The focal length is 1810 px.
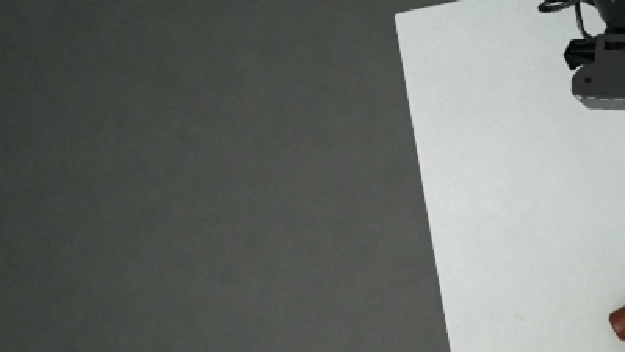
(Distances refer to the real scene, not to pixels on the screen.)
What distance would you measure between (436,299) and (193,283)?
0.365 meters

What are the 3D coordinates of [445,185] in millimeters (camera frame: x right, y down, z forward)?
(133, 9, 1803)

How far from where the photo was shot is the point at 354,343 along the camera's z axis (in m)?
2.586

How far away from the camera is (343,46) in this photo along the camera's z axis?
262.8 cm

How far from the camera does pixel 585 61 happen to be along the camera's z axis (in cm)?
154.3

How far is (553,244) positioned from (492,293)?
7.7 centimetres

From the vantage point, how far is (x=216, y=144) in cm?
266.9

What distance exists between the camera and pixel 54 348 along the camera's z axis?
2713mm

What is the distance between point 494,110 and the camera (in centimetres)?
179.6

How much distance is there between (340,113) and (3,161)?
1.739 ft

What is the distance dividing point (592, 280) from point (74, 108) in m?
1.184

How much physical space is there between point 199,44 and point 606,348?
3.634ft

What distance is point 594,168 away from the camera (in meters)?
1.763

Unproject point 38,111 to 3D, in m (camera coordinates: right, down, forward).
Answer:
(-0.413, -0.096, 2.751)

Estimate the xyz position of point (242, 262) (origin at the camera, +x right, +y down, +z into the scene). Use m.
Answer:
(-0.103, 0.126, 2.643)

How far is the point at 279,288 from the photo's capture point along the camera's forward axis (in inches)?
103.31

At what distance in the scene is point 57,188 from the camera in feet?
8.965

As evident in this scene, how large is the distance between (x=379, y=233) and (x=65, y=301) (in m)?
0.493
